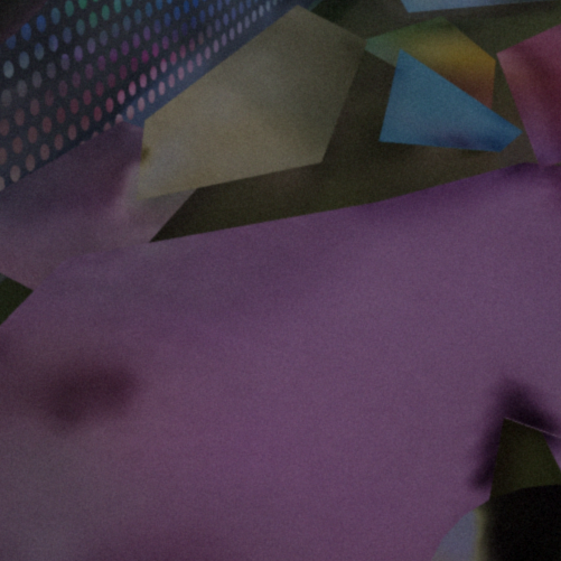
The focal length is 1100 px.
At what distance from the camera does the spot at (254,282) appear?
a) 61.0 cm
b) 31.7 cm
b
What distance separates the spot at (291,139) from the camera?
a) 6.9 cm
b) 43.6 cm
c) 12.7 cm
d) 23.5 cm
b
Estimate the camera's range to the spot at (468,516).
a) 15.6 cm
b) 22.8 cm
c) 33.3 cm
b
What's the depth to the spot at (296,379)?
a) 11.1 cm
b) 27.4 cm
c) 7.1 cm
d) 17.4 cm
b
dist the spot at (239,231) to the spot at (296,379)?
a) 8.5 cm
b) 12.8 cm
a
Is the spot at (496,233) or the spot at (175,492) the nearer one?
a) the spot at (496,233)
b) the spot at (175,492)
b
How far does the spot at (239,231) lie from the point of view of this shot?
a) 72.5 cm
b) 34.7 cm
b
